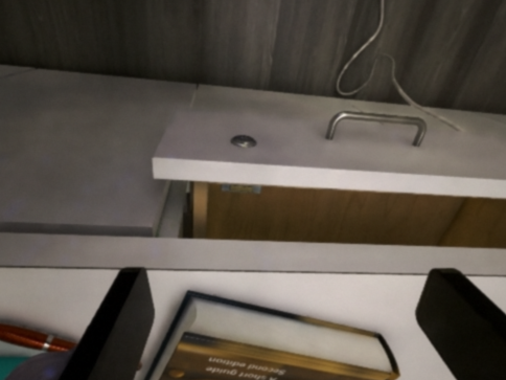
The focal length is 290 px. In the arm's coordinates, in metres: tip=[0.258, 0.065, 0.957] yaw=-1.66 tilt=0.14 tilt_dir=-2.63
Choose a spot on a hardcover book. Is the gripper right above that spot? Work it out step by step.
Hardcover book: pixel (268, 366)
Where the gripper would land: (223, 50)
Offset right in the image ≈ 0.009 m
Offset up in the image ≈ -0.149 m
Image right, in the arm's axes = (cos(yaw), sin(yaw)) = (cos(-1.66), sin(-1.66)) = (-0.089, -0.996)
Image up, in the arm's axes = (-sin(yaw), cos(yaw)) = (0.996, -0.089)
Move = offset right · image right + offset up · image up = 0.009 · (-0.089, -0.996) + (-0.149) · (0.996, -0.089) = (-0.149, 0.004) m
Target = tip + move = (0.258, 0.065) + (-0.149, 0.004) = (0.109, 0.069) m
Length of the move = √((-0.149)² + 0.004²) = 0.149 m
Lined up (within 0.02 m)? 0.149 ≥ 0.02, so no
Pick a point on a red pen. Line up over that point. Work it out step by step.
Red pen: pixel (33, 340)
Where the gripper would land: (223, 50)
Offset right in the image ≈ -0.175 m
Offset up in the image ≈ -0.141 m
Image right, in the arm's axes = (cos(yaw), sin(yaw)) = (cos(-1.66), sin(-1.66)) = (-0.089, -0.996)
Image up, in the arm's axes = (-sin(yaw), cos(yaw)) = (0.996, -0.089)
Move = offset right · image right + offset up · image up = -0.175 · (-0.089, -0.996) + (-0.141) · (0.996, -0.089) = (-0.125, 0.187) m
Target = tip + move = (0.258, 0.065) + (-0.125, 0.187) = (0.133, 0.252) m
Length of the move = √((-0.125)² + 0.187²) = 0.225 m
Lined up already (within 0.02 m)? 0.225 ≥ 0.02, so no
